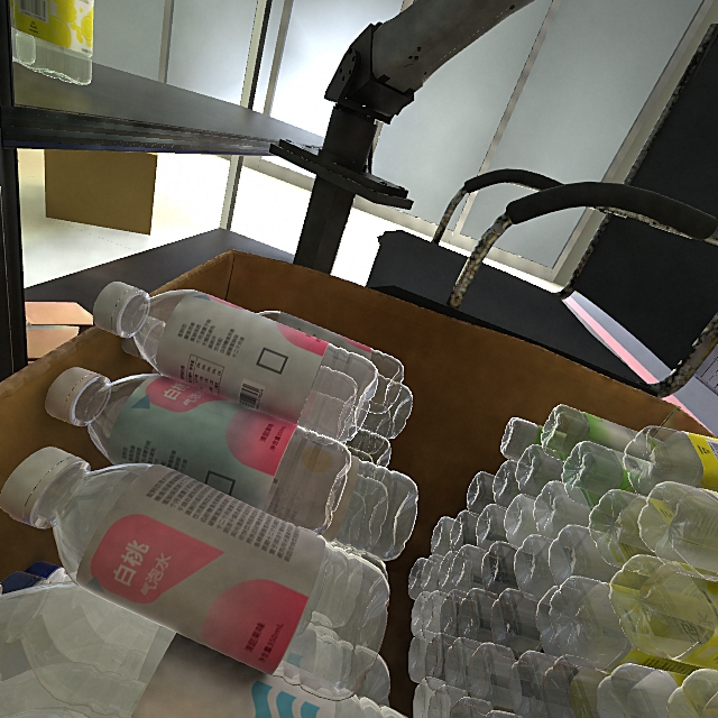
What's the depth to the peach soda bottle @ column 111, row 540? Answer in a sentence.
That's 16.3 cm.

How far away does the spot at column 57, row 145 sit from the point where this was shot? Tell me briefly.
Depth: 28.5 cm.

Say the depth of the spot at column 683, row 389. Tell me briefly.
Roughly 161.8 cm.

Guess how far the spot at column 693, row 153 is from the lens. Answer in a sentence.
That's 69.5 cm.

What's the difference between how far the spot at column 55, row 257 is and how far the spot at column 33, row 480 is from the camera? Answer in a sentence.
It's 108.9 cm deeper.

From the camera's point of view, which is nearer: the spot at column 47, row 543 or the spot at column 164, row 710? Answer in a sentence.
That's the spot at column 164, row 710.

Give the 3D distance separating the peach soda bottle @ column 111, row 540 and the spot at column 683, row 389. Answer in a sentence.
I get 199.1 cm.

